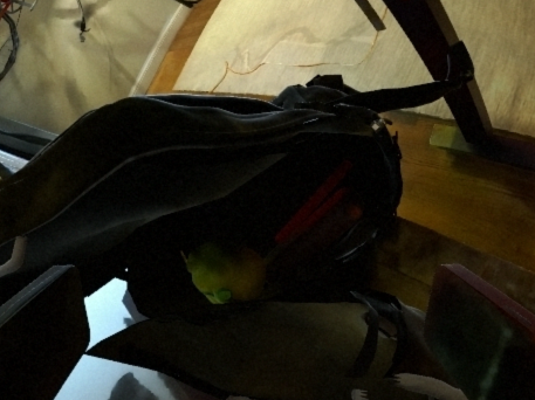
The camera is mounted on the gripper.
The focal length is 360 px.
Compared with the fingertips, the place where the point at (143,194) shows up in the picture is higher.
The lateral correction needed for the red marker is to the right.
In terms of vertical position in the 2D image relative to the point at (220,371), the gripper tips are further up.
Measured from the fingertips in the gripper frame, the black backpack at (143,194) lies 2.4 inches left, 0.4 inches up and 4.1 inches forward.
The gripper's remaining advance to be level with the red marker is 12.0 inches.
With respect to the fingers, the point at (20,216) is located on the left.
